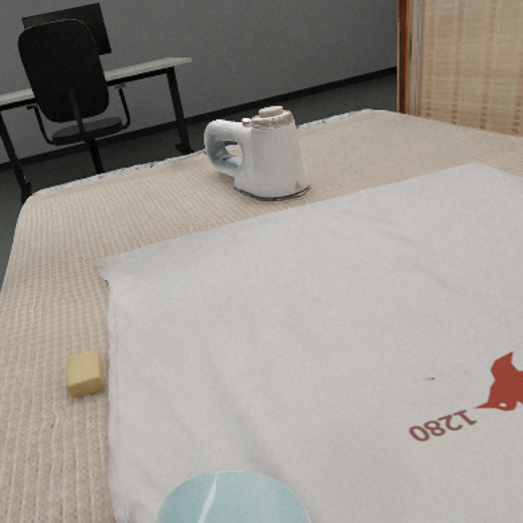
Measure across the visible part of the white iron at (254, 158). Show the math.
Physical size ≈ 11.3 cm
Edges: (249, 119), (261, 200)
Size in the image = √((261 - 249)² + (200 - 119)²) = 82 px
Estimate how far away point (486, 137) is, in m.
0.756
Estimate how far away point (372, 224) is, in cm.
55.1
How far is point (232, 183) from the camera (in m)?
0.797
